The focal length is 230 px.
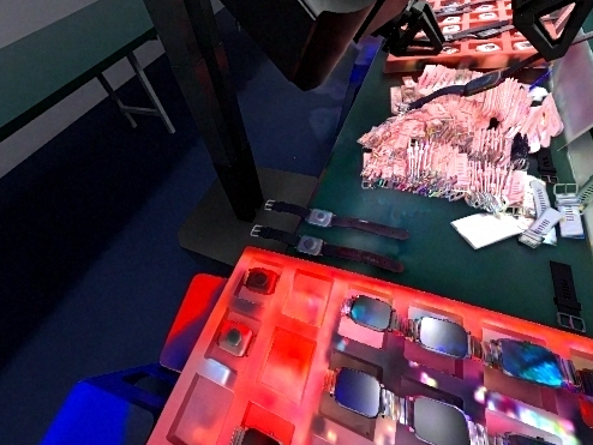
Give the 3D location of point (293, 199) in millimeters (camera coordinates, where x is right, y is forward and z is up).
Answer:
(-44, 1143, 101)

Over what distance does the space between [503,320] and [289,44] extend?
1.151ft

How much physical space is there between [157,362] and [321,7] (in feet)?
4.141

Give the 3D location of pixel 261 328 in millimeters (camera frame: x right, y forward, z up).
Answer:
(-51, 273, -136)

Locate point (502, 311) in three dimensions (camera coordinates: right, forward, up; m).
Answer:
(0.265, 0.341, -0.123)

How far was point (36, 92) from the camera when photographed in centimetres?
89.5

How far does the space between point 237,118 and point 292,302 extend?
0.671m

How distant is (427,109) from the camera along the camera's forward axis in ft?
1.669

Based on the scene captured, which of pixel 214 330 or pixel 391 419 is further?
pixel 214 330

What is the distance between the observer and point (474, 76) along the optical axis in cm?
61.4

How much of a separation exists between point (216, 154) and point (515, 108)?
0.750 metres

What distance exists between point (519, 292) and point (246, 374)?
0.383 meters

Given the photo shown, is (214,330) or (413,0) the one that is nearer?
(214,330)

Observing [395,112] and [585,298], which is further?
[395,112]

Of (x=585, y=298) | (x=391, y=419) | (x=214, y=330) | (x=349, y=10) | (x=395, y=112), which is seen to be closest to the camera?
(x=349, y=10)

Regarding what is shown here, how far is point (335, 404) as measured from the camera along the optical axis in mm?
239

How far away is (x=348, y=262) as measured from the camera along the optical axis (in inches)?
15.18

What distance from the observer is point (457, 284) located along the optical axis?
1.189 feet

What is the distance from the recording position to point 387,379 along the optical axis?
0.796 ft

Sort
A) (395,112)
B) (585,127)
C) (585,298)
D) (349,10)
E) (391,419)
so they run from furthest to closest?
(395,112), (585,127), (585,298), (391,419), (349,10)

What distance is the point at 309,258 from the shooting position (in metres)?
0.391

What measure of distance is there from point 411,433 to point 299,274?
0.198 m

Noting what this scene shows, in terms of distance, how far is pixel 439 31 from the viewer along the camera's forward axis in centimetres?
51.9
